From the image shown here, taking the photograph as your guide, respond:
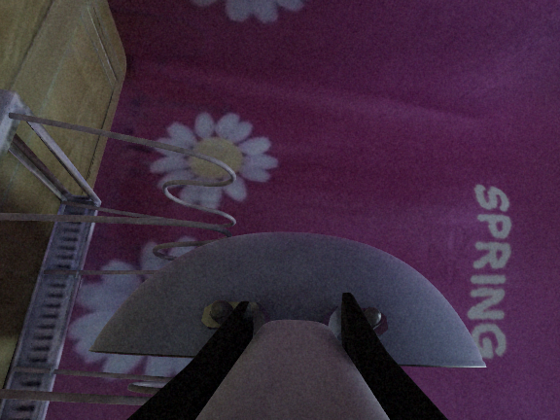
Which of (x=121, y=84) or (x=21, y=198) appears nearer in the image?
(x=21, y=198)

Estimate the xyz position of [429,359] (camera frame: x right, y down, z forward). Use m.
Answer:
(0.081, 0.080, 0.170)

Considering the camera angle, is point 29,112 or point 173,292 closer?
point 173,292

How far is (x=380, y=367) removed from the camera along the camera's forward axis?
2.84 inches

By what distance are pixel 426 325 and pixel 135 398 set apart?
0.18 metres

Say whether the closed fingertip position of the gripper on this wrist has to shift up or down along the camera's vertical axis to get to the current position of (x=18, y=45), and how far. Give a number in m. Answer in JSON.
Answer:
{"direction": "up", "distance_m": 0.185}

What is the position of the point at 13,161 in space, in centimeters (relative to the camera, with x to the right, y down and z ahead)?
(-24.2, -4.4, 33.5)

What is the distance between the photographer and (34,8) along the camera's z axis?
1.146 ft

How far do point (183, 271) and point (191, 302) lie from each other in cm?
3.5

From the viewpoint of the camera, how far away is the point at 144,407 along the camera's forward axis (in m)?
0.07

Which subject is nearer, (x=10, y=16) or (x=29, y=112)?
(x=29, y=112)

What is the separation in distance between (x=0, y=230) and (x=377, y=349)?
365 mm

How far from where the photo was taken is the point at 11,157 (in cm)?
33.2

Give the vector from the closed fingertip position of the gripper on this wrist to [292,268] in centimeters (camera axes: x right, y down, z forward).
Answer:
(0.2, 0.0, 8.1)

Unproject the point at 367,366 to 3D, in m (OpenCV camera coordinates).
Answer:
(0.020, 0.035, 0.073)

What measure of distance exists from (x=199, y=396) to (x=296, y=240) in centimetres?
16.0

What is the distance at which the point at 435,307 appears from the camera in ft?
0.67

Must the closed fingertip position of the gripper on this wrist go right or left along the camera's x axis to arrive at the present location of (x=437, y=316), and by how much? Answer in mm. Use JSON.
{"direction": "right", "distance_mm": 93}

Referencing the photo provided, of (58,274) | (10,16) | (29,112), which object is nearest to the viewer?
(29,112)

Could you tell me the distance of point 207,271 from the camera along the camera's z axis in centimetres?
21.0

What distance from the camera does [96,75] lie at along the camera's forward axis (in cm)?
49.0

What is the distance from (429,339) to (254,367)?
15.3 centimetres

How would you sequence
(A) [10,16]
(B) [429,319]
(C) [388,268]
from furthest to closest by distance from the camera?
(A) [10,16] > (C) [388,268] > (B) [429,319]

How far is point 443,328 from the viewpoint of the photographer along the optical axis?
0.19 metres

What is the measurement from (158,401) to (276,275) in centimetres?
12.3

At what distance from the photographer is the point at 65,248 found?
0.41m

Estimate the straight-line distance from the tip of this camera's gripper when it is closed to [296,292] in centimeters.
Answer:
6.7
